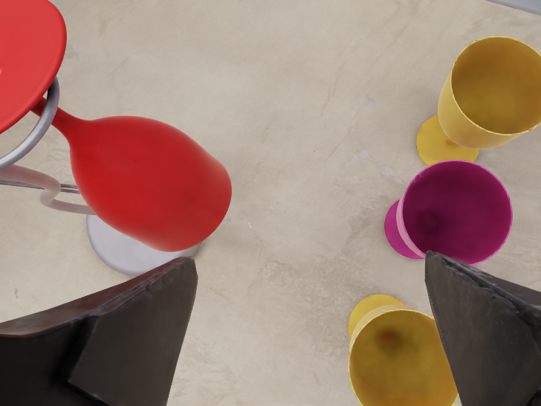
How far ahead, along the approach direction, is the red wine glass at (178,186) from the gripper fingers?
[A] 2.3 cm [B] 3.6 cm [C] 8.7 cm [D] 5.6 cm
[C] 8.7 cm
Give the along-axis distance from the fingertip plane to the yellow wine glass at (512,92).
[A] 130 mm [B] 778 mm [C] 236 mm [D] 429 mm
[C] 236 mm
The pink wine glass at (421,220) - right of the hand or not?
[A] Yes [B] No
[A] Yes
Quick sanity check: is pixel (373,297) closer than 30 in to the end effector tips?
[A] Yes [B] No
[A] Yes
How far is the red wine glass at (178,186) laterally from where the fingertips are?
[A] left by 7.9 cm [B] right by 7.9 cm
[A] left by 7.9 cm
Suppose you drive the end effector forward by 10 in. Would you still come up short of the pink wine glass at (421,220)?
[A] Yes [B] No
[B] No
